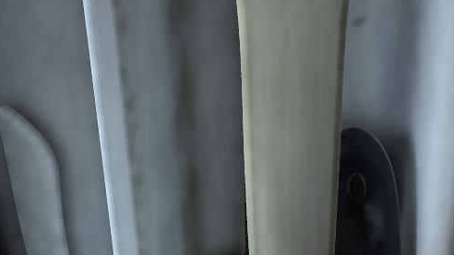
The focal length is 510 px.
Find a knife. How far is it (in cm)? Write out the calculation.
Position in the image: (40, 190)
Endpoints: (27, 254), (67, 246)
Apparent span = sqrt((67 - 27)**2 + (254 - 246)**2) = 41 px
Actual span ~ 1.4 cm
Distance from the camera = focal length * actual span / apparent span = 510 * 1.4 / 41 = 17.4 cm
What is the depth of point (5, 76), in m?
0.172
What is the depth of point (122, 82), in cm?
13.2
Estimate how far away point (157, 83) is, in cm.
15.3
